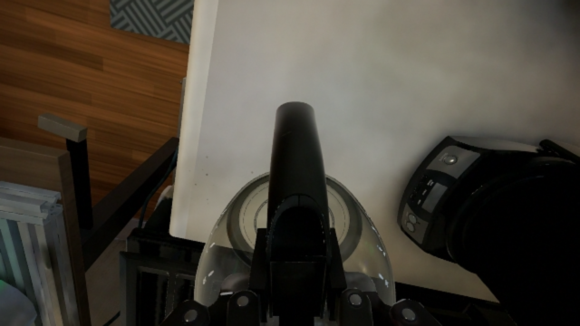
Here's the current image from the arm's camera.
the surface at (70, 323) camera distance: 0.534 m
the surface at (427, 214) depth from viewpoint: 0.320 m
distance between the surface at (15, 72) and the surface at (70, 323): 1.195 m
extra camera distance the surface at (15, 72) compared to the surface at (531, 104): 0.841 m
